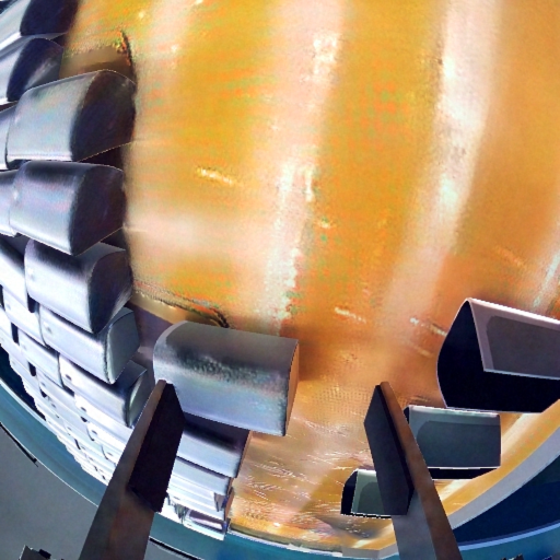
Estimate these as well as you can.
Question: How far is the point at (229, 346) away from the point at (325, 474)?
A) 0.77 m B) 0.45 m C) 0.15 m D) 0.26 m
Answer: C

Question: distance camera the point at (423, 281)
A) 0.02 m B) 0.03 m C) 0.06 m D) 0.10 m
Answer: D

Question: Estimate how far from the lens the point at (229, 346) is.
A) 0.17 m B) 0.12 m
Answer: B

